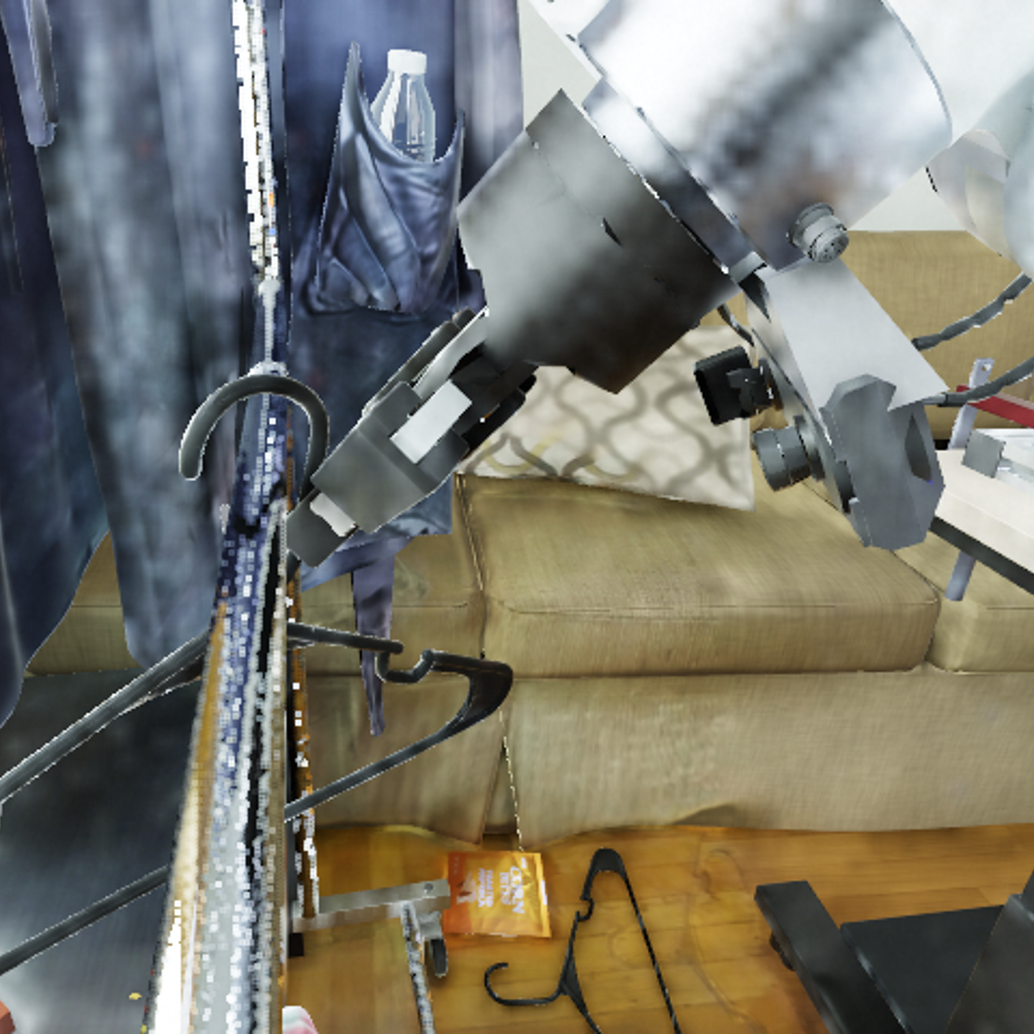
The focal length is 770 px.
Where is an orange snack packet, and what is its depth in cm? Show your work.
Position in the image: (494, 901)
Opposite edges: (496, 934), (499, 851)
Span in the image = √((499 - 496)² + (934 - 851)²) = 83 px
True span ≈ 12.3 cm
Depth = focal length · true span / span in the image = 770 · 12.3 / 83 = 114.1 cm
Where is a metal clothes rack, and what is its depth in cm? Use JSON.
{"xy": [214, 879], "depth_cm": 10.9}
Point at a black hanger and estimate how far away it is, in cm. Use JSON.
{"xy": [22, 774], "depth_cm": 25.6}
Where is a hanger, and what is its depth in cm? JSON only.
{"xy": [569, 970], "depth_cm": 101.4}
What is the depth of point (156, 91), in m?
0.609
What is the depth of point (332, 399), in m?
0.728
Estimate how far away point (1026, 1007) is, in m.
0.624
